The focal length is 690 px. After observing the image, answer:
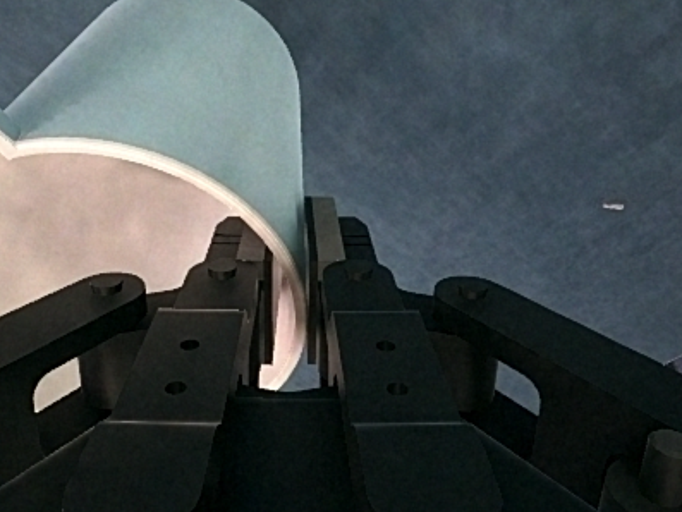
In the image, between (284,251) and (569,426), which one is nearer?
(569,426)

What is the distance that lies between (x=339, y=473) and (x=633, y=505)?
0.035m

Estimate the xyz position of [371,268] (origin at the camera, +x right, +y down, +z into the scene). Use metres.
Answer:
(0.005, 0.002, 0.117)

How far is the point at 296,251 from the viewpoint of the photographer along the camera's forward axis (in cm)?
13.2

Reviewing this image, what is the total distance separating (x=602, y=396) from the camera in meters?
0.091

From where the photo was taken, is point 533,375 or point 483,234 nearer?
point 533,375

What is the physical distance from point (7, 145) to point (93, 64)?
3.5 centimetres

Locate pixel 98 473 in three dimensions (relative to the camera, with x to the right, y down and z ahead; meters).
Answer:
(-0.022, 0.020, 0.063)

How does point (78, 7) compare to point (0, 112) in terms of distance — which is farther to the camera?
point (78, 7)

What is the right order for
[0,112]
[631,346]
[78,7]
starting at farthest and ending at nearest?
[631,346]
[78,7]
[0,112]

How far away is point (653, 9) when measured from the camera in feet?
0.830

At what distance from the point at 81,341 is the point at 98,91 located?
5.0 centimetres

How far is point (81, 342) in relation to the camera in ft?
0.329

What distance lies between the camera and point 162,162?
11.2cm

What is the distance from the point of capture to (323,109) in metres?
0.280

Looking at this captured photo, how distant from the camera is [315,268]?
12.5cm

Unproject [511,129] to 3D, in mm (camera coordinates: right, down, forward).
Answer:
(70, -52, 286)

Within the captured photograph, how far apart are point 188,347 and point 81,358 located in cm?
3.1

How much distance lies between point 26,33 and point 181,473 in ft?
0.813

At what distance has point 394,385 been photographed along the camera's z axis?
0.082 metres

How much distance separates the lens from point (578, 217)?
314 mm

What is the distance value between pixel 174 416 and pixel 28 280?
111 mm

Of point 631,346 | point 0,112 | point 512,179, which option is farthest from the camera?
point 631,346
